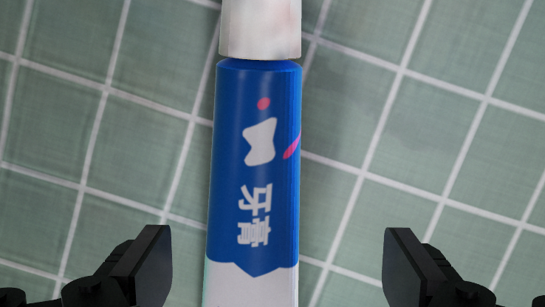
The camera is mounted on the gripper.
Estimate how far from the lens the spot at (359, 75) is.
7.8 inches
distance from camera to the spot at (187, 98)?
8.0 inches
What's the range from the camera to the spot at (410, 273)?
4.8 inches
Distance from the spot at (269, 228) to the spot at (543, 195)?
4.9 inches
What is the depth value of the spot at (238, 174)?
7.1 inches
What's the range from the camera to the spot at (543, 195)?
8.3 inches
Could you check if the spot at (269, 228) is closer to the camera than 3.2 inches?
No
